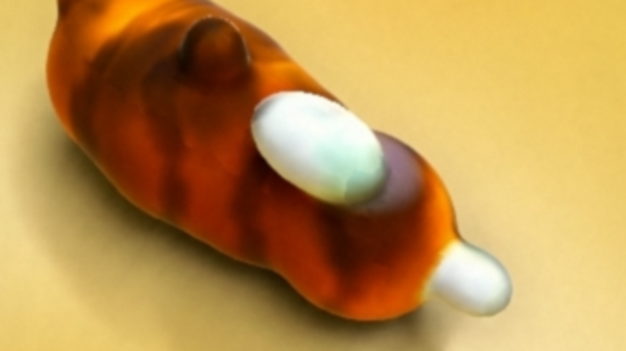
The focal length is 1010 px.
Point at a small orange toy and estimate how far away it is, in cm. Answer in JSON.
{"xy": [367, 248], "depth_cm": 12.4}
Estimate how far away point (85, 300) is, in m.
0.148
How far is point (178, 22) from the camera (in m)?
0.138
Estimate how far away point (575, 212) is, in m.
0.156
